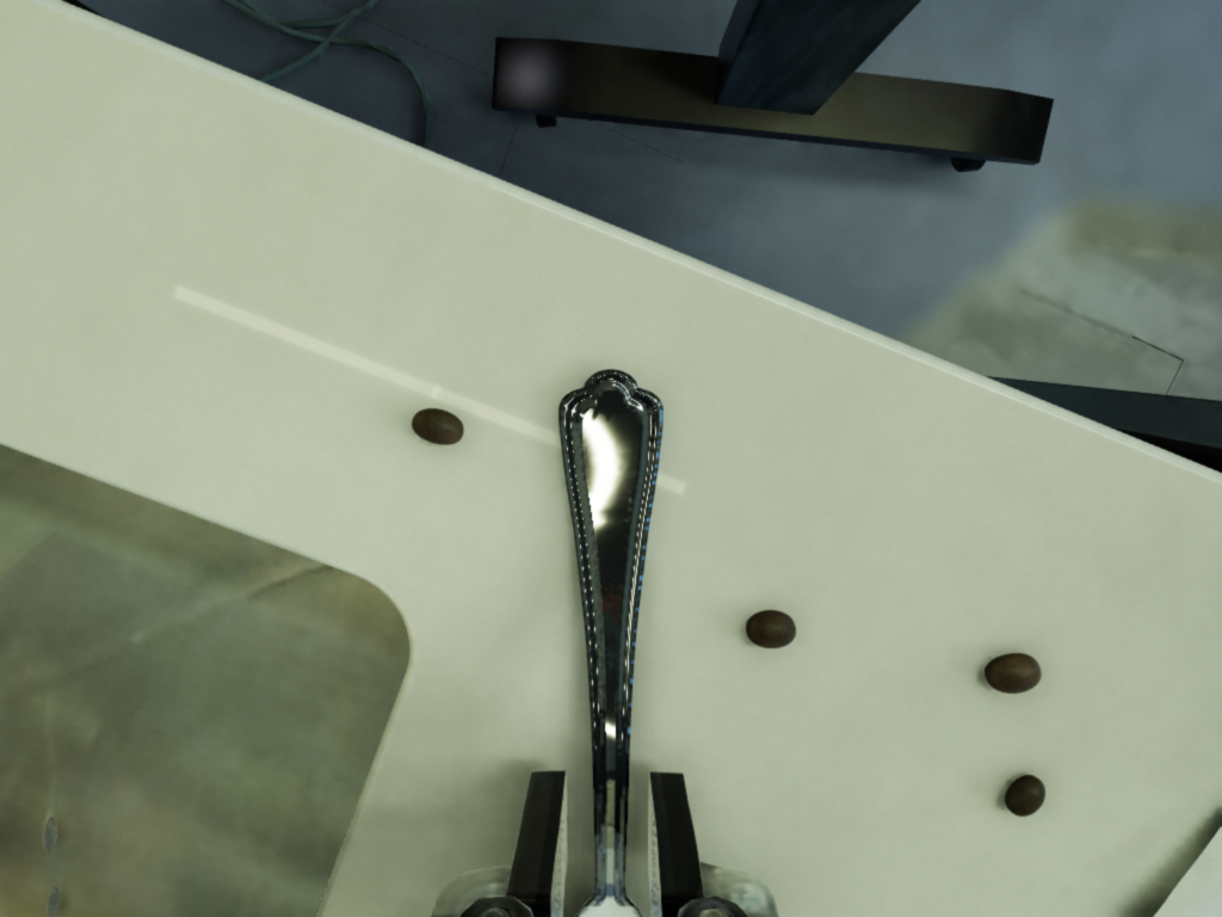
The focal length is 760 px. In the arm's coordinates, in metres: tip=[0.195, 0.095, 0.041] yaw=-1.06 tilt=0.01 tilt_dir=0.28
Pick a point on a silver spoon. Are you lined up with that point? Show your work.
Silver spoon: pixel (602, 459)
Going straight down, the gripper lands at: (607, 789)
Offset right in the image: about -0.001 m
Offset up in the image: about 0.073 m
Image right, in the arm's axes = (cos(yaw), sin(yaw)) = (cos(-1.06), sin(-1.06)) = (0.489, -0.872)
Image up, in the arm's axes = (-sin(yaw), cos(yaw)) = (0.872, 0.489)
Move = offset right * image right + offset up * image up = -0.001 * (0.489, -0.872) + 0.073 * (0.872, 0.489) = (0.063, 0.037) m
Target = tip + move = (0.195, 0.095) + (0.063, 0.037) = (0.258, 0.132) m
Distance to move = sqrt(0.063^2 + 0.037^2) = 0.073 m
Lined up (within 0.02 m)? 0.073 >= 0.02, so no
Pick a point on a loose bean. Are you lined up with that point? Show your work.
Loose bean: pixel (425, 424)
Going straight down, the gripper lands at: (607, 789)
Offset right in the image: about -0.035 m
Offset up in the image: about 0.080 m
Image right, in the arm's axes = (cos(yaw), sin(yaw)) = (cos(-1.06), sin(-1.06)) = (0.489, -0.872)
Image up, in the arm's axes = (-sin(yaw), cos(yaw)) = (0.872, 0.489)
Move = offset right * image right + offset up * image up = -0.035 * (0.489, -0.872) + 0.080 * (0.872, 0.489) = (0.053, 0.070) m
Target = tip + move = (0.195, 0.095) + (0.053, 0.070) = (0.248, 0.165) m
Distance to move = sqrt(0.053^2 + 0.070^2) = 0.088 m
Lined up (within 0.02 m)? 0.088 >= 0.02, so no
